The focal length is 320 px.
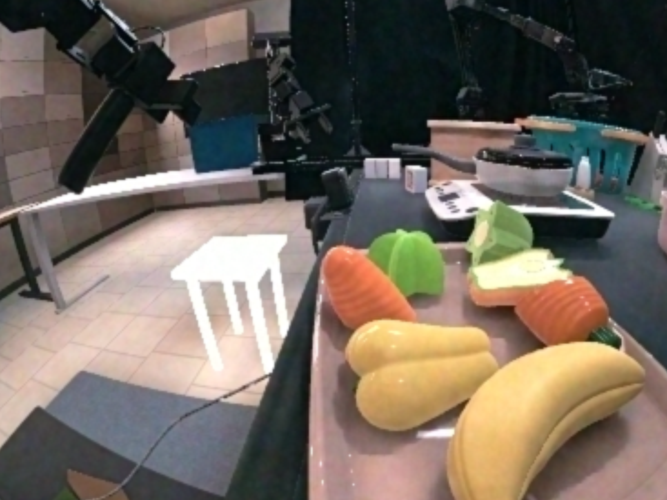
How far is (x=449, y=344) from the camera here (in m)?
0.108

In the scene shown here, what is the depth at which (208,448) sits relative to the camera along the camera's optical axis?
832mm

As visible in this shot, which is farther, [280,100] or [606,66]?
[606,66]

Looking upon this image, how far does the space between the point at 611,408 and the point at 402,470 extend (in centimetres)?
7.1

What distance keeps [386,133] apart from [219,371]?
1.081 meters

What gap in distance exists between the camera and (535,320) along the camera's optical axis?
0.387 ft

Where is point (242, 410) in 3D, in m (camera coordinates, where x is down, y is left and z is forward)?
(0.552, 0.317, 0.995)

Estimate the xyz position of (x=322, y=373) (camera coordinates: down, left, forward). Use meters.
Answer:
(0.046, 0.004, 0.114)

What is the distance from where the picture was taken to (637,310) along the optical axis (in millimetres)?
137

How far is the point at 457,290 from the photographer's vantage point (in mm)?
184

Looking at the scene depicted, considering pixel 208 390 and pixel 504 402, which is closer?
pixel 504 402

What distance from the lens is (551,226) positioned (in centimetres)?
23.3

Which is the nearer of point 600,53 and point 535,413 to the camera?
point 535,413

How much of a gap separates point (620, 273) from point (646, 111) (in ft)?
2.413

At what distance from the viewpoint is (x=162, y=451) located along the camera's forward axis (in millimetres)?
796

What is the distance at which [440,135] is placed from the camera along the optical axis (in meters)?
0.474

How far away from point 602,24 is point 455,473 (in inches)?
45.37
